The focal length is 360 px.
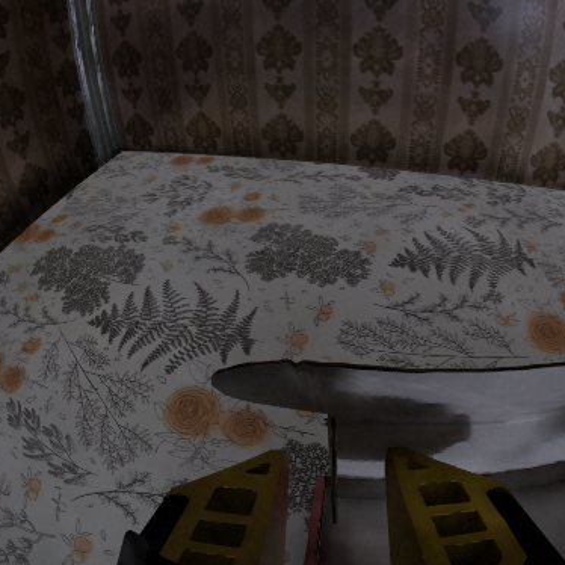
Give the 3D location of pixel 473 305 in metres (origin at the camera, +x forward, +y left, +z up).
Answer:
(0.284, -0.165, -0.026)

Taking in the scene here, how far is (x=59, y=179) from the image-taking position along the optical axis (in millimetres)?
539

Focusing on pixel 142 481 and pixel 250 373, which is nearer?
pixel 250 373

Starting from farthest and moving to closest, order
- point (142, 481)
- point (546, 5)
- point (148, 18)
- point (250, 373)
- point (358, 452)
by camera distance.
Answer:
point (148, 18), point (546, 5), point (142, 481), point (358, 452), point (250, 373)

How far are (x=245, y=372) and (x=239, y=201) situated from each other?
38.5 centimetres

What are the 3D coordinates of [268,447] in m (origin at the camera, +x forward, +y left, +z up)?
(0.222, 0.012, -0.109)

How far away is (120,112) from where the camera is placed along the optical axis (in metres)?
0.57

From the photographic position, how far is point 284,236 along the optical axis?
376 mm

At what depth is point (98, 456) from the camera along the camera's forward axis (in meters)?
0.22

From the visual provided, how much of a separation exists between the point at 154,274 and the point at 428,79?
0.42 m

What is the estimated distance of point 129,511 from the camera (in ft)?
0.62

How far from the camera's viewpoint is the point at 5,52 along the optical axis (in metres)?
0.35

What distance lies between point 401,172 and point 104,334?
1.346 feet

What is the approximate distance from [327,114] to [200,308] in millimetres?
341

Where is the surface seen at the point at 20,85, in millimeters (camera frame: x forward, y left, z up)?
(398, 424, 270)

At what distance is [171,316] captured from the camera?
0.31 m

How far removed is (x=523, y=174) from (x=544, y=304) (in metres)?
0.28

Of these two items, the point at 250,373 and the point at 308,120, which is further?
the point at 308,120

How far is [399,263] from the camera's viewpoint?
1.091ft

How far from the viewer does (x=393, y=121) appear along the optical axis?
454mm

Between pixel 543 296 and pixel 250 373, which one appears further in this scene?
pixel 543 296

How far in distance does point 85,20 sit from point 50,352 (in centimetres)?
52.7

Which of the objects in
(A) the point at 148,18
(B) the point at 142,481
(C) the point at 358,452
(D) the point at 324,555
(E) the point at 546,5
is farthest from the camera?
(A) the point at 148,18
